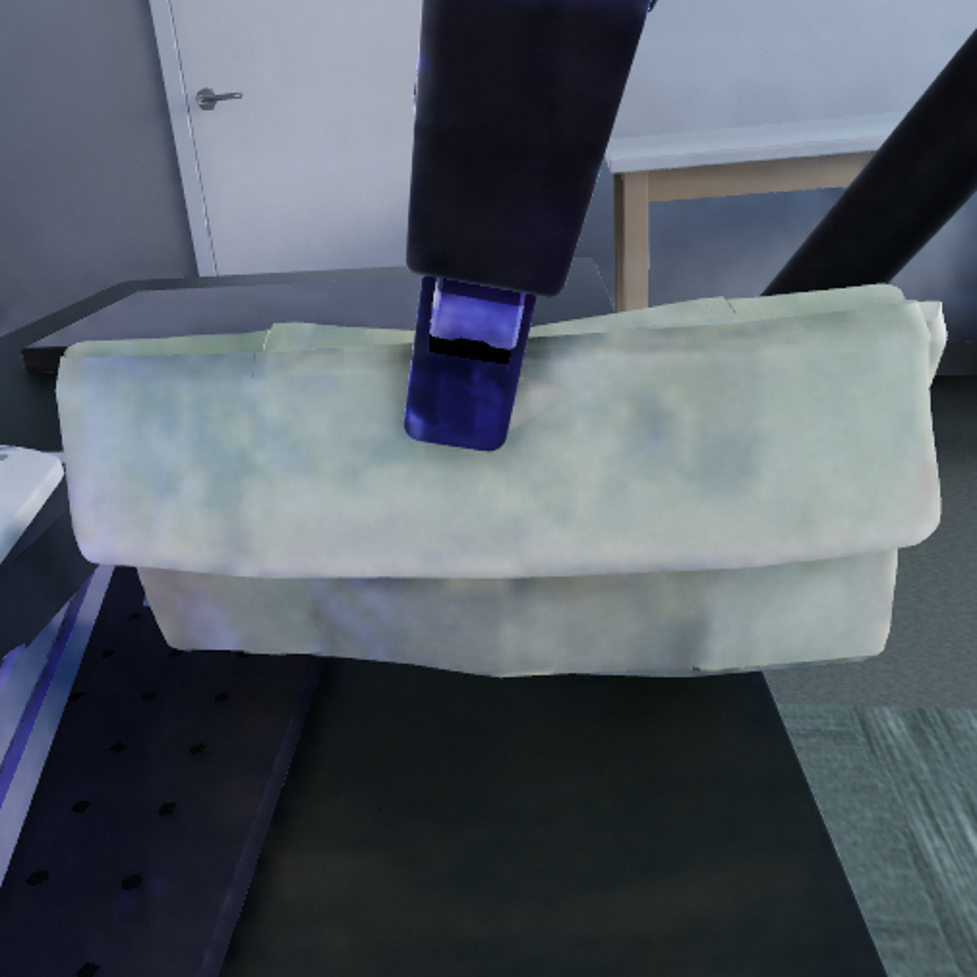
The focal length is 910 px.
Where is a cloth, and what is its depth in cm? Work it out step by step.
Pixel: (262, 471)
Endpoints: (73, 527), (938, 470)
Size in the image = √((938 − 73)² + (527 − 470)²) = 867 px
True size ≈ 19.4 cm
Depth = focal length × true size / size in the image = 910 × 19.4 / 867 = 20.4 cm
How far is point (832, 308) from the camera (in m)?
0.201
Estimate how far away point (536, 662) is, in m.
0.256
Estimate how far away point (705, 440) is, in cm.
19.6
